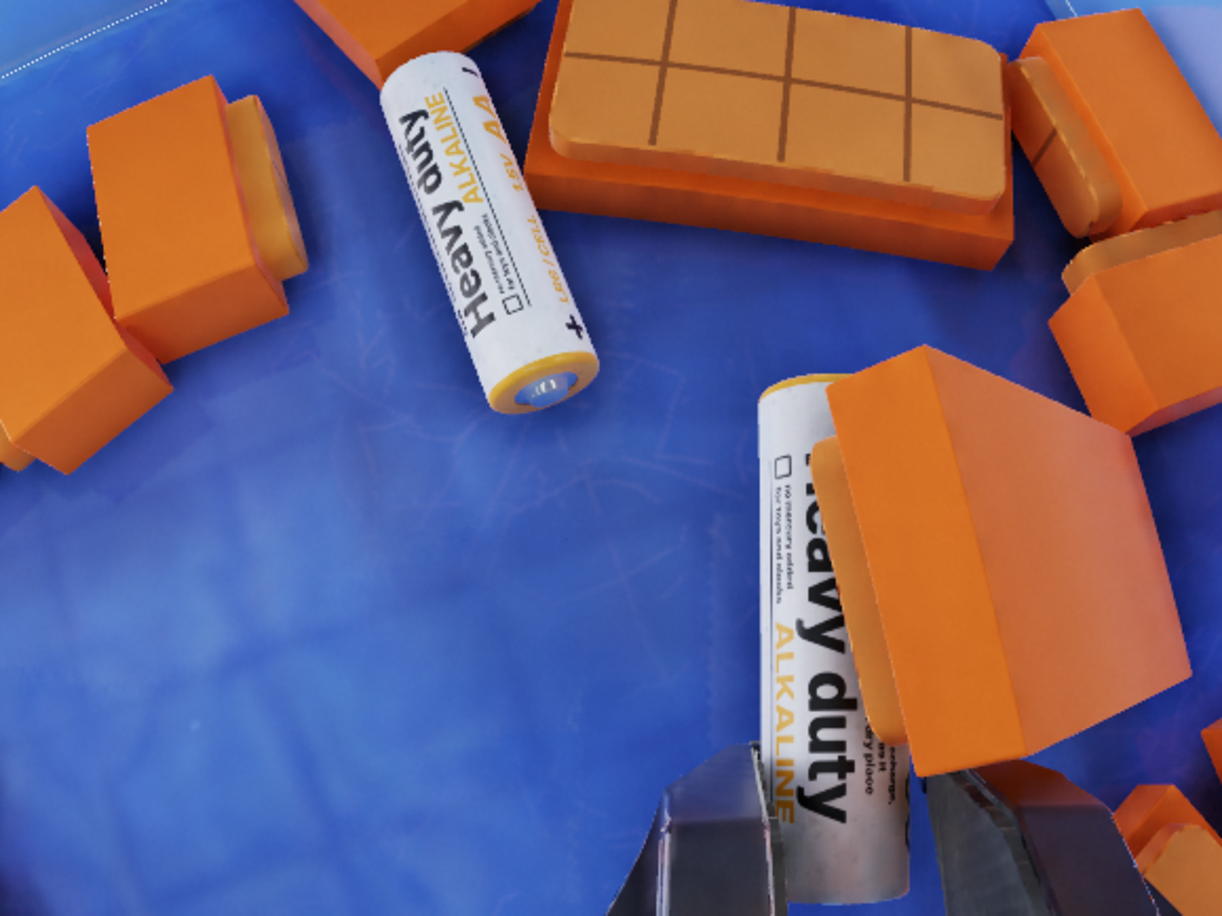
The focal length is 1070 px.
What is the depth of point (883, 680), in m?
0.084
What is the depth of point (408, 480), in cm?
13.1
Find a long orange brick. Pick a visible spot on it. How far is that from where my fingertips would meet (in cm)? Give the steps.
Where the fingertips would meet: at (827, 762), depth ≈ 10.4 cm
Long orange brick: at (1005, 494), depth ≈ 8.4 cm
Forward = object depth − fingertip depth = 8.4 − 10.4 = -2.0 cm
Right of the fingertips ≈ 1.1 cm
Down from the fingertips ≈ -2.5 cm
Total distance = √(forward² + right² + down²) = √((-2.0)² + 1.1² + (-2.5)²) = 3.4 cm
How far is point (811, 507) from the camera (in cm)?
9.7
